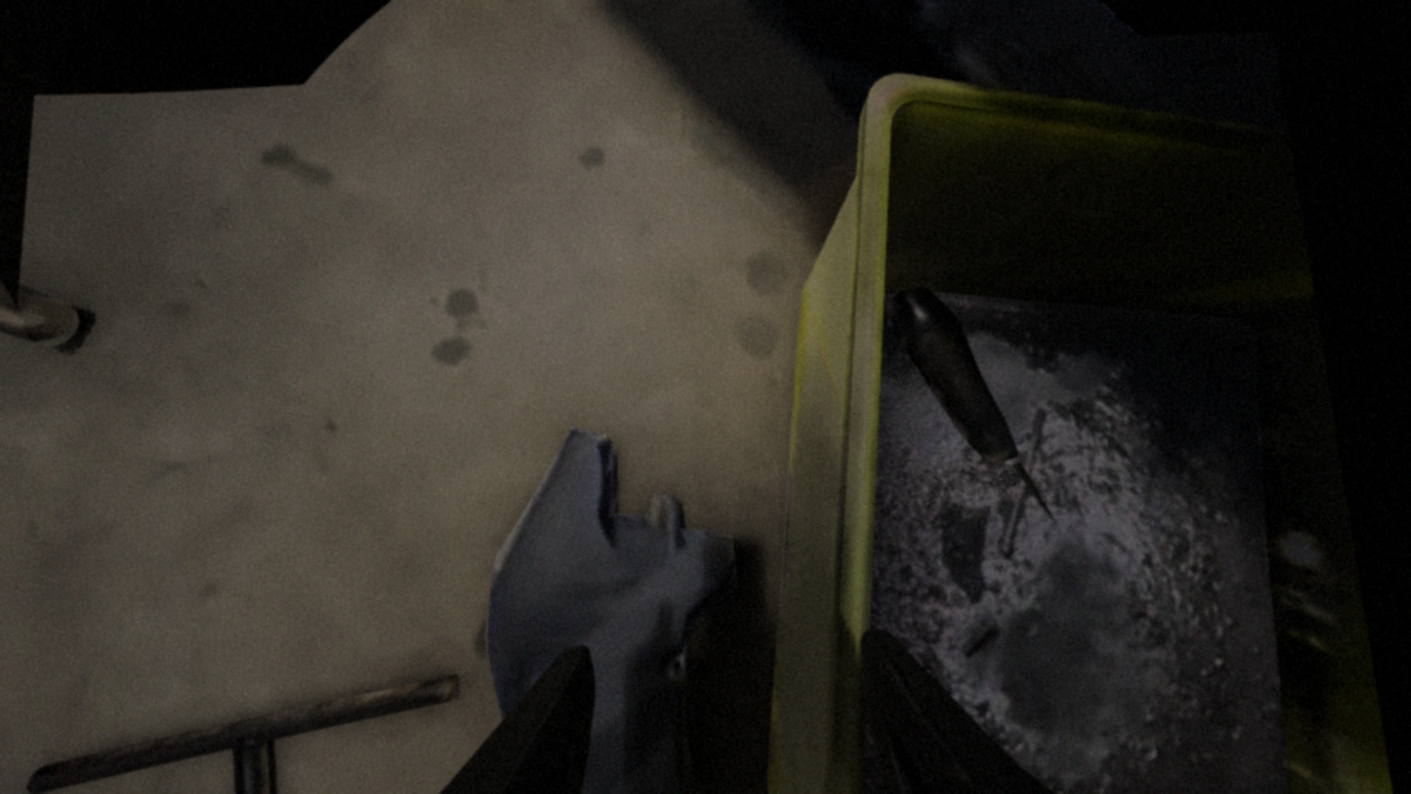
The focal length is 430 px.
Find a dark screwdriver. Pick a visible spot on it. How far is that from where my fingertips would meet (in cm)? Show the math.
Where the fingertips would meet: pixel (725, 656), depth ≈ 9.4 cm
Dark screwdriver: pixel (950, 382), depth ≈ 28.5 cm
Forward = object depth − fingertip depth = 28.5 − 9.4 = 19.1 cm
Right of the fingertips ≈ 15.6 cm
Down from the fingertips ≈ -6.6 cm
Total distance = √(forward² + right² + down²) = √(19.1² + 15.6² + (-6.6)²) = 25.5 cm
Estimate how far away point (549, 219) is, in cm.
31.7
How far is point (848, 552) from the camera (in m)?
0.137
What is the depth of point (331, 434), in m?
0.288
